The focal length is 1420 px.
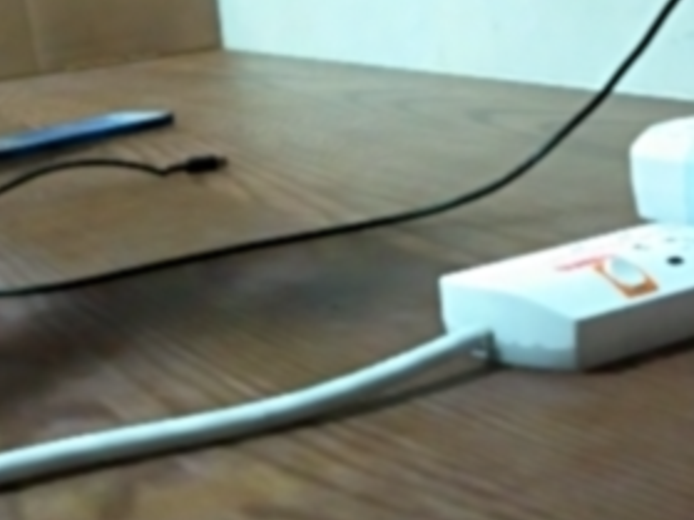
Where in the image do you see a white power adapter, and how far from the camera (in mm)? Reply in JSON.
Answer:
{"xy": [677, 187], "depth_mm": 535}

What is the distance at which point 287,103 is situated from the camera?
1.19 meters

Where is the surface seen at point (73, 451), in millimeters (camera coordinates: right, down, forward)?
(-83, 58, 428)

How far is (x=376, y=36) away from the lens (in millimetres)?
1374

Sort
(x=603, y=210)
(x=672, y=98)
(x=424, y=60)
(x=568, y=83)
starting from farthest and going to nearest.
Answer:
(x=424, y=60)
(x=568, y=83)
(x=672, y=98)
(x=603, y=210)

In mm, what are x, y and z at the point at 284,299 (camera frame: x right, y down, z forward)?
(-26, 17, 598)

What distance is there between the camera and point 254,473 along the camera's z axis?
0.41 metres

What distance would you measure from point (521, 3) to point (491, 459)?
797 mm

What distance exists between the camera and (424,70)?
1.31m

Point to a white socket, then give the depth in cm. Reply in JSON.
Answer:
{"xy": [650, 282], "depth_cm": 48.4}

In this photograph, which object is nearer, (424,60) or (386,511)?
(386,511)

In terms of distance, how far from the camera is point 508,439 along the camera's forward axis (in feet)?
1.38

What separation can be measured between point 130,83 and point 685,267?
103.1 cm

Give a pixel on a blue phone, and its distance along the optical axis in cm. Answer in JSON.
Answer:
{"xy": [3, 148], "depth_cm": 103.6}

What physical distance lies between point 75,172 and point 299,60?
572 mm

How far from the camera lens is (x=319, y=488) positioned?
399 mm

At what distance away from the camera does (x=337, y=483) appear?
15.81 inches

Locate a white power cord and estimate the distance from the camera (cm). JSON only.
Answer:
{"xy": [100, 449], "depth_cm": 43.0}

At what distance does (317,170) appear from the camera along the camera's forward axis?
881mm

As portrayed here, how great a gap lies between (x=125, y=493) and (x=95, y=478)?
18mm

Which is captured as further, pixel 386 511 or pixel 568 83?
pixel 568 83
